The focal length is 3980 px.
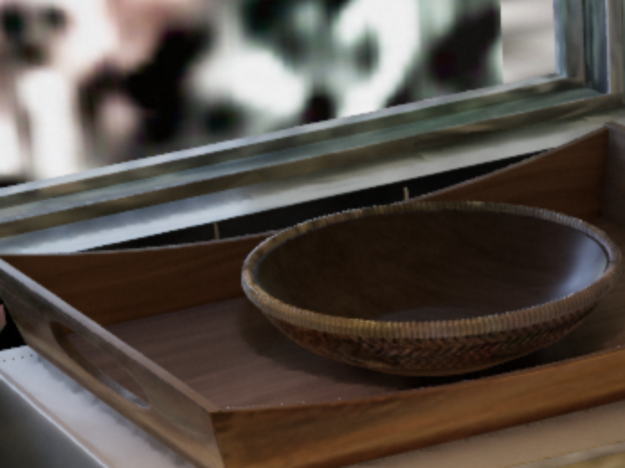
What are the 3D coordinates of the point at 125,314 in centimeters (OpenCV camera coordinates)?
(-12.8, 5.5, 271.9)

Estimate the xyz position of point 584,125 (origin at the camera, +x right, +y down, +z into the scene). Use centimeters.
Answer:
(20.7, -8.3, 302.9)

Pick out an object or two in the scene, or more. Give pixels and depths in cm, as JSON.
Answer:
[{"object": "brown wooden dish", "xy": [425, 306], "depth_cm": 268.5}]

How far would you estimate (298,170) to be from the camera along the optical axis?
9.670 ft

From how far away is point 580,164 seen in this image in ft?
9.424

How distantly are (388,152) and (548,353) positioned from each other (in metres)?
0.400

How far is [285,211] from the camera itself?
9.431ft

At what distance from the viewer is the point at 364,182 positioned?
115.01 inches

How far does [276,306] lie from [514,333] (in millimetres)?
155

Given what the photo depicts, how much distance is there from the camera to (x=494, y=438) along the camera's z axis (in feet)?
8.202

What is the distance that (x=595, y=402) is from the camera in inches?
99.71

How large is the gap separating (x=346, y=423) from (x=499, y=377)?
0.357ft

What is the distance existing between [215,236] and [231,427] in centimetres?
47.0

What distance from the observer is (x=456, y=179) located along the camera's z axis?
2.938 m

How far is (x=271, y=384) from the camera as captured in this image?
2593mm
